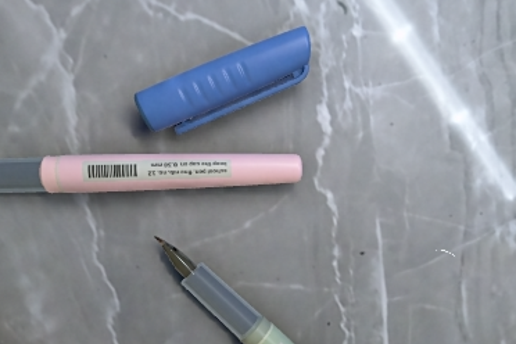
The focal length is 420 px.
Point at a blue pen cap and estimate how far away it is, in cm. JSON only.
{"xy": [219, 96], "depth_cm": 13.4}
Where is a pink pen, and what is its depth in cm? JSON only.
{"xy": [46, 179], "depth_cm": 12.8}
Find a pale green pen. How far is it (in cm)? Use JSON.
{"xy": [211, 297], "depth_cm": 14.0}
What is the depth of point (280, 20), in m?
0.146
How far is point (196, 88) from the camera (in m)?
0.131
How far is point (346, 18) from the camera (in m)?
0.150
